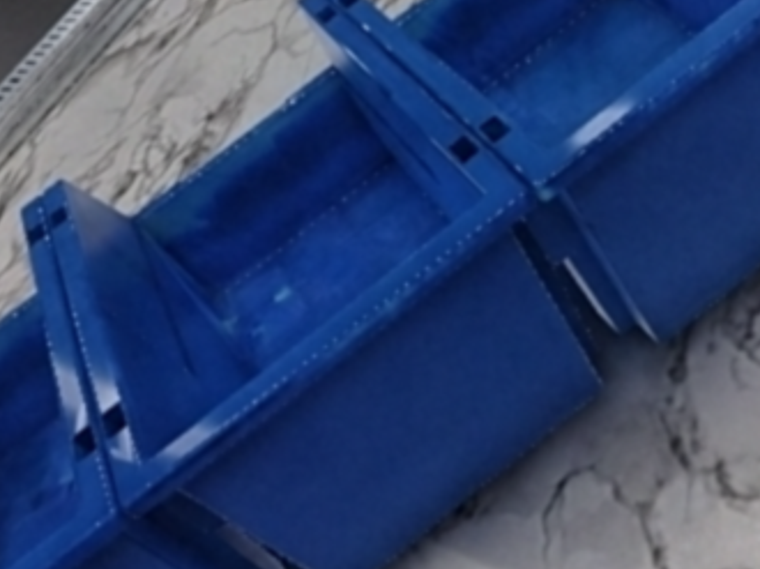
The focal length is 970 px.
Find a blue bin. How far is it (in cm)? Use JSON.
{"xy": [233, 376], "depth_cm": 44.2}
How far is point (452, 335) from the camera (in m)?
0.320
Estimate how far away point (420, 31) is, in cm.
50.1
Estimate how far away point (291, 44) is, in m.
0.659
